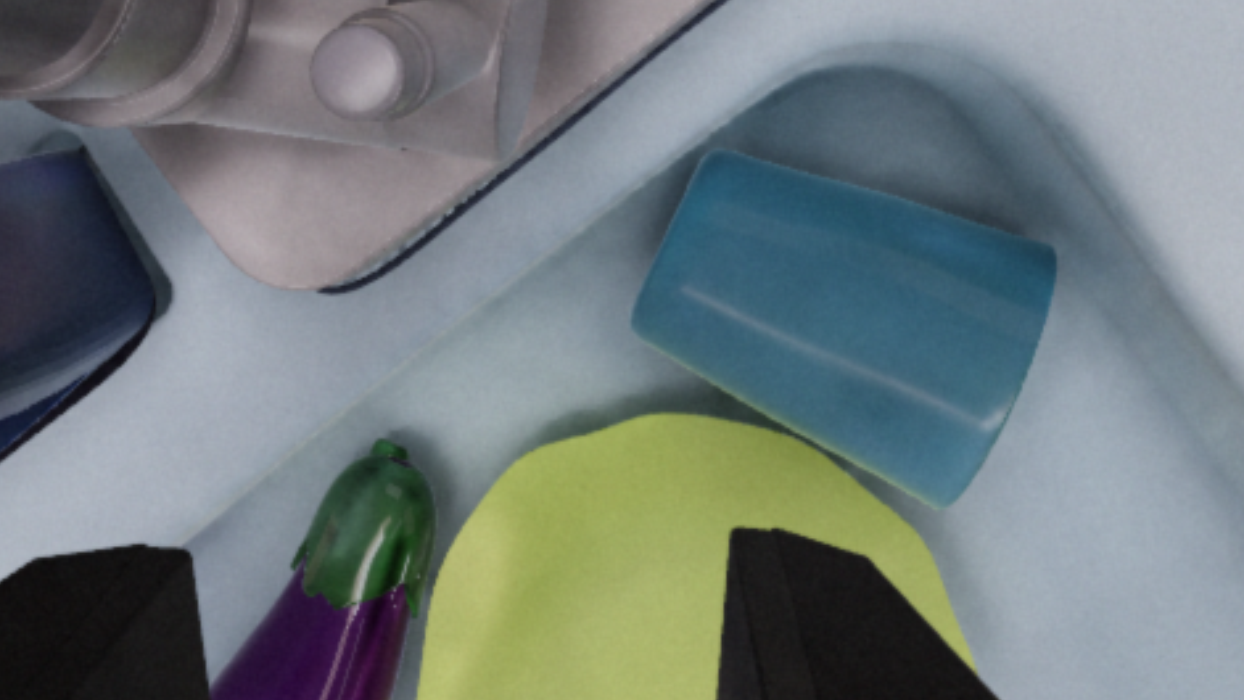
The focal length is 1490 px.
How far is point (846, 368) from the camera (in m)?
0.187
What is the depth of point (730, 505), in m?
0.220
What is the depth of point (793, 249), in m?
0.191
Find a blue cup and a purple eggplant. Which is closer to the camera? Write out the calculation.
Blue cup: at (888, 350), depth: about 18.6 cm
Purple eggplant: at (320, 666), depth: about 21.3 cm
Compare the depths: 18.6 < 21.3
Closer: blue cup
